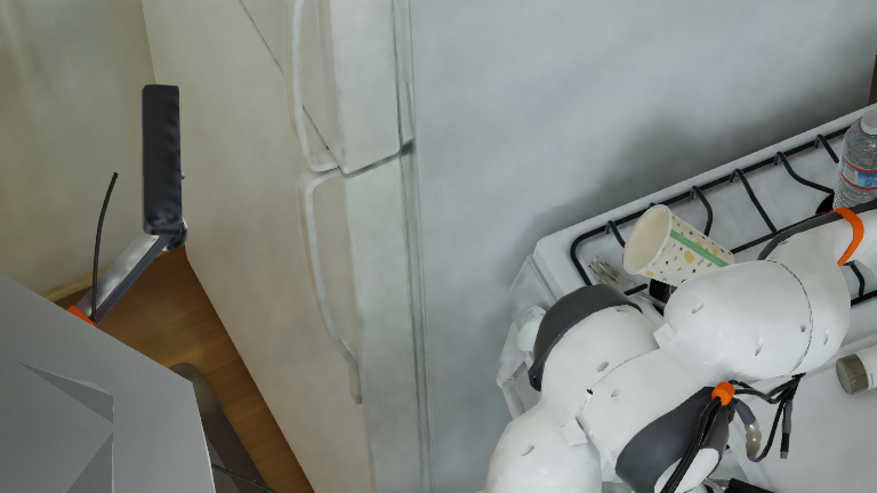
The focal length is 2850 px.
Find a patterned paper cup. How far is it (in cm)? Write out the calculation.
Location: (656, 250)
Edge pixels: (658, 280), (695, 229)
Size in the image = √((695 - 658)² + (280 - 229)²) = 63 px
Physical size ≈ 7.4 cm
Depth = focal length · physical size / size in the image = 2850 · 7.4 / 63 = 334.8 cm
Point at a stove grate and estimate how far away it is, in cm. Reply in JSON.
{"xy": [708, 207], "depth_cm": 344.4}
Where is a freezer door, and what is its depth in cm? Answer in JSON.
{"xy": [337, 97], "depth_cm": 311.3}
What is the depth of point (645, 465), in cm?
254.3
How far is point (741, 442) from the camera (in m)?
3.25
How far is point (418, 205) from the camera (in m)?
3.36
